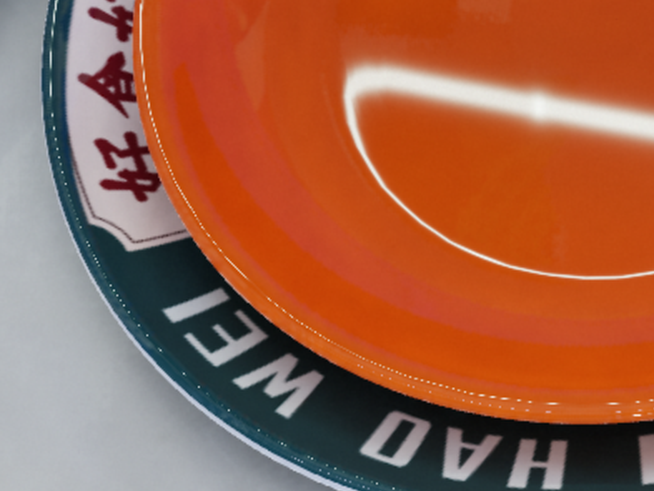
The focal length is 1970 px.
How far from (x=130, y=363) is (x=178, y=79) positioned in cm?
4.7

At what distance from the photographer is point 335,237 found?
30.5 centimetres

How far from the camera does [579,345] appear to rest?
0.938 ft

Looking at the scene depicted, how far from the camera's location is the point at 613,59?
0.31m

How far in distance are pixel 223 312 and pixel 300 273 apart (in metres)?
0.02

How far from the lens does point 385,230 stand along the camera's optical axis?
0.31 metres

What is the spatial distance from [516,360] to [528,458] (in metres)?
0.01

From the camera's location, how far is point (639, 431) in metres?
0.28

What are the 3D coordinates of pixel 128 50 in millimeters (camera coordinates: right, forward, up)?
(-33, 333, 32)

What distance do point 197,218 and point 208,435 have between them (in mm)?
37

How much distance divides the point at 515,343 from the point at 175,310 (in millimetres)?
54

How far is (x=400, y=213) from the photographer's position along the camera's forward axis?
1.010 feet

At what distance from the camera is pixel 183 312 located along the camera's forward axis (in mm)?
305

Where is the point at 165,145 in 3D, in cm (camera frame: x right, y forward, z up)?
(-2.5, 30.5, 1.5)

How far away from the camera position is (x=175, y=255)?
1.026 feet

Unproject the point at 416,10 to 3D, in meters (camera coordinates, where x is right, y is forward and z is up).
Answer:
(0.015, 0.325, 0.039)

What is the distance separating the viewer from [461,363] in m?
0.28
